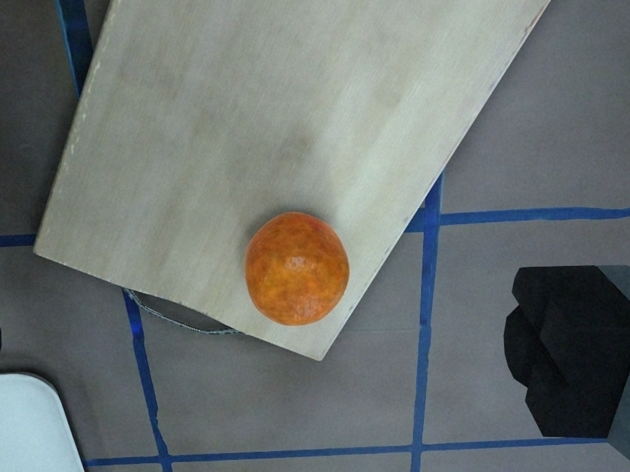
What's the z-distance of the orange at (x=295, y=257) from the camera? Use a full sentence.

The depth of the orange at (x=295, y=257) is 338 mm.

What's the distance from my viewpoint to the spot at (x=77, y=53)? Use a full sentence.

The z-distance from the camera to the spot at (x=77, y=53) is 354 mm.

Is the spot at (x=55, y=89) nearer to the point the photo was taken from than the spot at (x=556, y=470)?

yes

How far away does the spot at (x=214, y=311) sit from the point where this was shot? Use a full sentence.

The estimated depth of the spot at (x=214, y=311) from the camera is 430 mm.

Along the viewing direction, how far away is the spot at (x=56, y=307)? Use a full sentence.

Measured from the camera, the spot at (x=56, y=307) is 442 mm away.

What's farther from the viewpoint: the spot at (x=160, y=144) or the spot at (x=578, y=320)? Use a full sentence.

Depth comparison of the spot at (x=160, y=144) and the spot at (x=578, y=320): the farther is the spot at (x=160, y=144).

